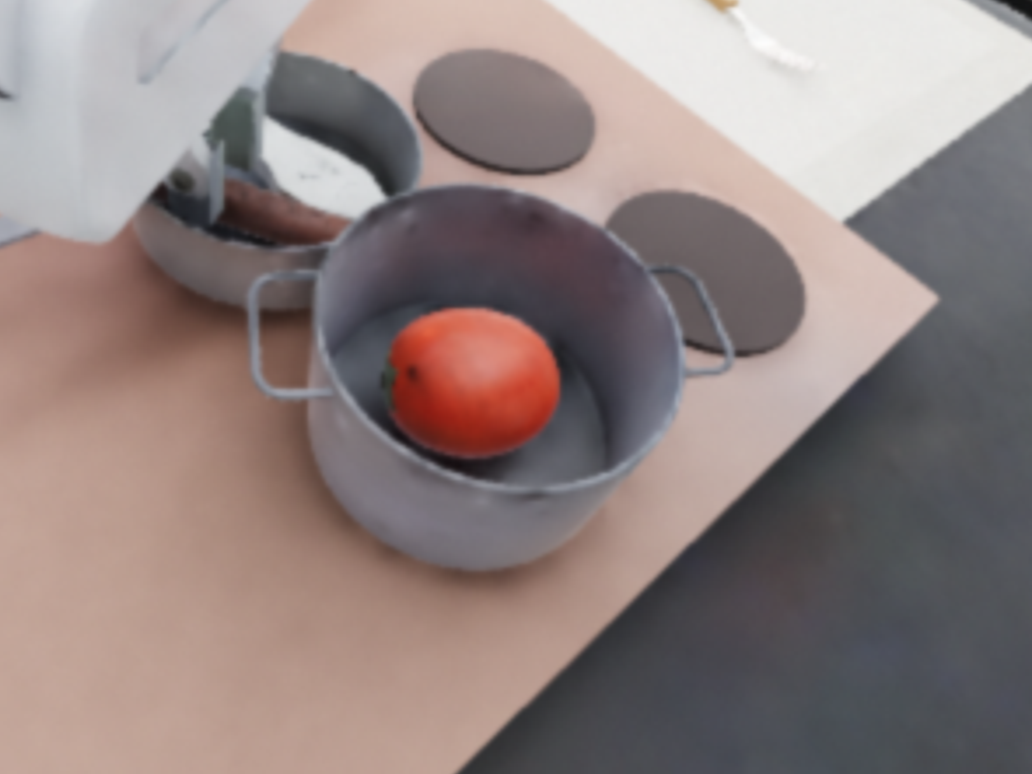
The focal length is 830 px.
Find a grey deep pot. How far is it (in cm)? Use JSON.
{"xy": [421, 253], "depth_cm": 31.5}
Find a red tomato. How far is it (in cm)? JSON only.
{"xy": [432, 383], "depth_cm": 26.5}
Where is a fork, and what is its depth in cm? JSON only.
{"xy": [767, 47], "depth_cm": 61.6}
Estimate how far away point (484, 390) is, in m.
0.264
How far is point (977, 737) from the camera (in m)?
0.317
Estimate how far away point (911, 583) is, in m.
0.354
